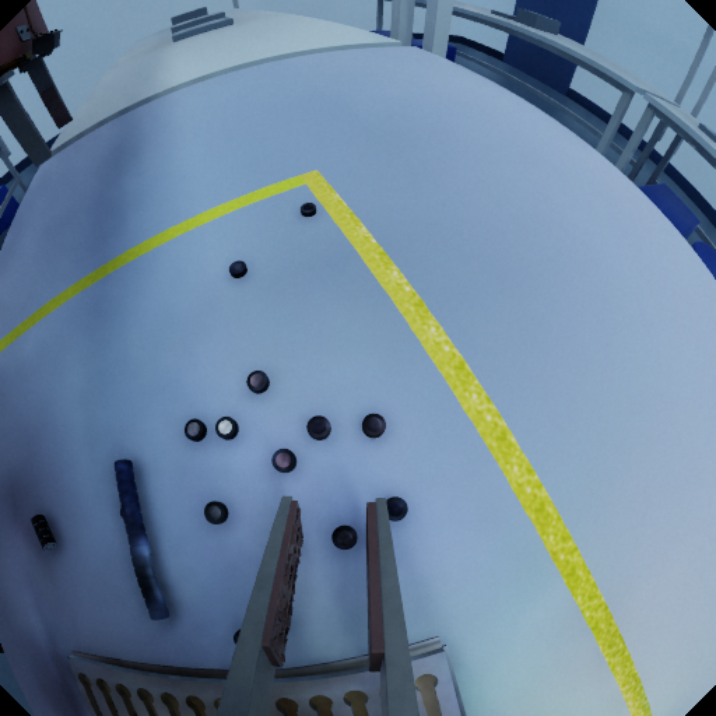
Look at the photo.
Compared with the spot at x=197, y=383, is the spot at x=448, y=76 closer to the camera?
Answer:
No
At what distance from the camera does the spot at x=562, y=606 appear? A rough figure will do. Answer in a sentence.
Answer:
The spot at x=562, y=606 appears at a camera distance of 4 inches.
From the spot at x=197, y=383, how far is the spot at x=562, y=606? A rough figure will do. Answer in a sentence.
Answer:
The straight-line distance between the spot at x=197, y=383 and the spot at x=562, y=606 is 9 inches.
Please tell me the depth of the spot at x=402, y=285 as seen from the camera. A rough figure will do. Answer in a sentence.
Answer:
The camera's distance to the spot at x=402, y=285 comes out to 7 inches.
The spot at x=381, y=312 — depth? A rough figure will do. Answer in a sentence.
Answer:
From where the picture was taken, the spot at x=381, y=312 is about 7 inches away.
